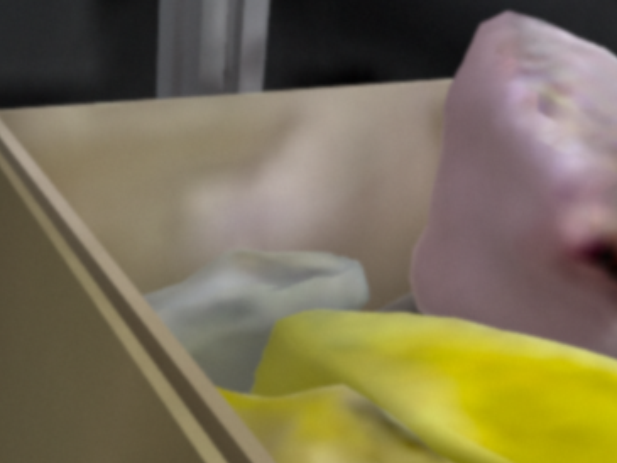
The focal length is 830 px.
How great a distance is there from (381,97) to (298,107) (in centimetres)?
3.9

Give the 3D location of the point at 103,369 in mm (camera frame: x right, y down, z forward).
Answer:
(-32, 22, 126)

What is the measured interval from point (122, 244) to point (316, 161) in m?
0.084

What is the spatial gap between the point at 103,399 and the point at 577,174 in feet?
0.524

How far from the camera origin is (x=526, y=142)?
0.255m

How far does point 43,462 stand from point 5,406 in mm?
27

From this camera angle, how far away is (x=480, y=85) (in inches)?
10.80

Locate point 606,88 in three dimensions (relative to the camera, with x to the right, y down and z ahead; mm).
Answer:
(83, -42, 268)

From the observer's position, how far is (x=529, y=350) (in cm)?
21.1

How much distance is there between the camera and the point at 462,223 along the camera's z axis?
0.283 metres

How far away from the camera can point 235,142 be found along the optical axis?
0.956ft

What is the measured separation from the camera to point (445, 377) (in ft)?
0.627

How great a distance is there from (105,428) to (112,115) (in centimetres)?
15.3

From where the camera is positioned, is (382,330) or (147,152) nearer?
(382,330)

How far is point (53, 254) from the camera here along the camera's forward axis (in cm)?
15.0

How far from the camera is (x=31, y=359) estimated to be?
155 millimetres

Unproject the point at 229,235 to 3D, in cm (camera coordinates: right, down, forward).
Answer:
(-2.9, 0.2, 30.1)

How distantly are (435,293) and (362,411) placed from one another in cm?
12.8

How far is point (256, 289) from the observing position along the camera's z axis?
8.69 inches
